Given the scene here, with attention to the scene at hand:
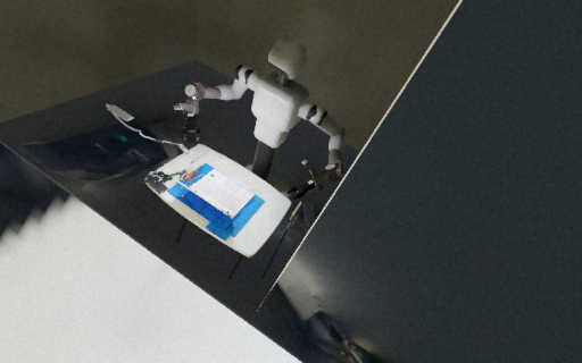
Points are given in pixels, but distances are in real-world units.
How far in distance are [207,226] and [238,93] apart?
840 mm

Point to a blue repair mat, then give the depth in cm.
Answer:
(231, 226), 131.3 cm

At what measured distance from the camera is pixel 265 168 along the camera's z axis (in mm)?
1687

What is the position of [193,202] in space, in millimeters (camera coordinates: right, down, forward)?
(-526, 114, 1344)

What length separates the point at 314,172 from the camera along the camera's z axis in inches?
51.49

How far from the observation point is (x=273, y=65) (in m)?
1.148

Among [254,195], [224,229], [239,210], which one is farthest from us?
[254,195]

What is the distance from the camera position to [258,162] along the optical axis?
165.8 cm

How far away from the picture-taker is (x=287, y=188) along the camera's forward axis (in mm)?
2144

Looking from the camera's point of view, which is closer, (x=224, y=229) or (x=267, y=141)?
(x=224, y=229)

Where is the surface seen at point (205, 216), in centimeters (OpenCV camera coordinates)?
(-45.3, 18.3, 131.0)

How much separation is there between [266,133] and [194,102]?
0.427 meters

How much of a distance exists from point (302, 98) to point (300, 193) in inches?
19.45

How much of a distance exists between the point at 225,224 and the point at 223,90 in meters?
0.811

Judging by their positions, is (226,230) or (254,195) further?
(254,195)

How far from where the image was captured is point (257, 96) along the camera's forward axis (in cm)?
131.2

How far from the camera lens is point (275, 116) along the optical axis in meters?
1.329

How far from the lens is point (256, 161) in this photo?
166.9 centimetres
